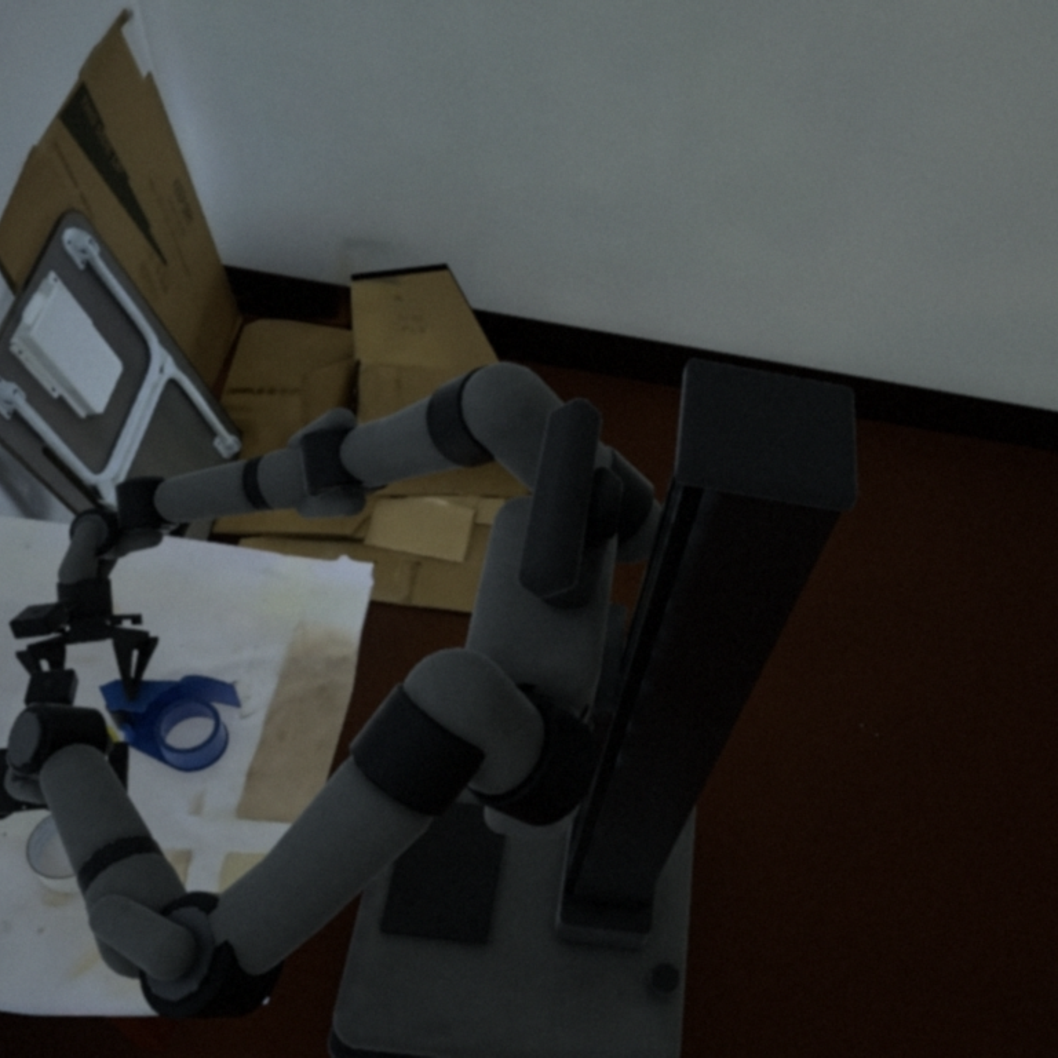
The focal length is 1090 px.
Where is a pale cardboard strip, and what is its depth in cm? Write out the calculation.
Pixel: (423, 525)
Opposite edges: (372, 515), (470, 534)
Size in the image = √((470 - 372)² + (534 - 515)²) = 100 px
Real size ≈ 19.3 cm
Distance from the camera = focal length × real size / size in the image = 1090 × 19.3 / 100 = 210.4 cm
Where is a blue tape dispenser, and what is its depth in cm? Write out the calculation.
Pixel: (145, 729)
Opposite edges: (169, 680), (174, 768)
Size in the image = √((174 - 169)² + (768 - 680)²) = 88 px
Real size ≈ 10.4 cm
Distance from the camera = focal length × real size / size in the image = 1090 × 10.4 / 88 = 128.8 cm
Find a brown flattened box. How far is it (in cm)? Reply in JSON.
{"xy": [130, 179], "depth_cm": 185.5}
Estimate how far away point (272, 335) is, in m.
2.365
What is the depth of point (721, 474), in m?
0.741
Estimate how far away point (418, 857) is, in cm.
156.4
